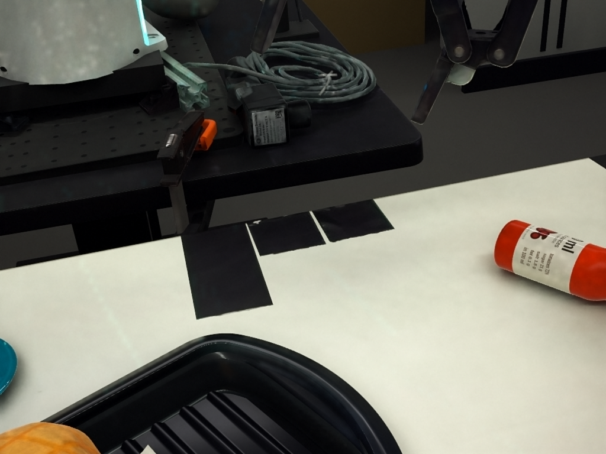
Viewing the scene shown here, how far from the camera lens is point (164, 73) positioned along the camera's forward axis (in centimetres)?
73.9

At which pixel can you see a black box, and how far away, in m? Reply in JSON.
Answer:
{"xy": [249, 96], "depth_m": 0.693}

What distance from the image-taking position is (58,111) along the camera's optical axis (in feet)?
2.508

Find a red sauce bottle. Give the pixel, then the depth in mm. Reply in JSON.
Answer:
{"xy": [531, 243], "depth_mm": 482}

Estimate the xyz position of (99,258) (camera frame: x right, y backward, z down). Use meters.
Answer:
(-0.146, -0.555, 0.023)

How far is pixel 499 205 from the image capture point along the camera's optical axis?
583mm

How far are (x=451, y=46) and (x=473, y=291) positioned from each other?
17.9 centimetres

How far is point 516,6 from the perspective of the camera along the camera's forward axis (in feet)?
1.175

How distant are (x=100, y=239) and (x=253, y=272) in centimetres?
37.8

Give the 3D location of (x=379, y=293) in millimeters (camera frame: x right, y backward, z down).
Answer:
(49, -498, 43)

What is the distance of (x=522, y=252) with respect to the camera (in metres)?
0.484

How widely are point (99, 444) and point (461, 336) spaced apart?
212mm

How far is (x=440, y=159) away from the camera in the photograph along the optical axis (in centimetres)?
235.4

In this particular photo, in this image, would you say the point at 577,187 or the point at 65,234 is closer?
the point at 577,187

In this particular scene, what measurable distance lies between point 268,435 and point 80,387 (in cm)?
11.9

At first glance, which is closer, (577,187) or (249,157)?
(577,187)

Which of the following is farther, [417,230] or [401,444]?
[417,230]

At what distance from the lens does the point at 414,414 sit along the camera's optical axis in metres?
0.405

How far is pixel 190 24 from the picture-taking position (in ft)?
3.195
